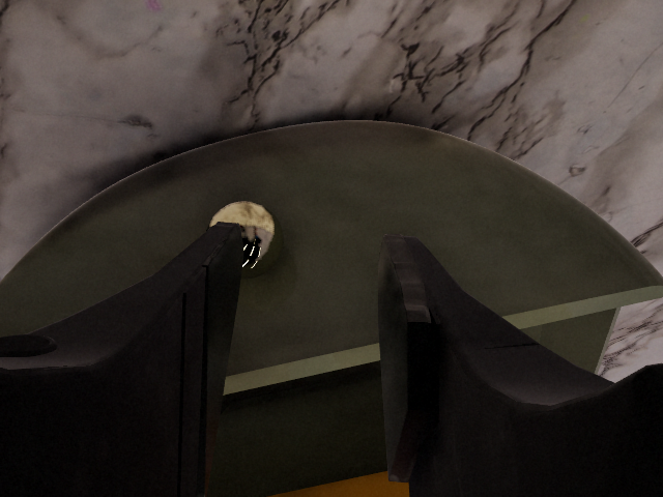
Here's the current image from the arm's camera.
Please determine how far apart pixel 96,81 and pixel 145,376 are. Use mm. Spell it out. One hundred fifty-three millimetres
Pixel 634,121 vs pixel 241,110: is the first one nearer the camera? Nope
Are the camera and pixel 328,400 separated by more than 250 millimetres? Yep
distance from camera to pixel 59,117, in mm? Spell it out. Two hundred twenty-four millimetres
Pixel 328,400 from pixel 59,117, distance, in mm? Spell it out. One hundred ninety-eight millimetres
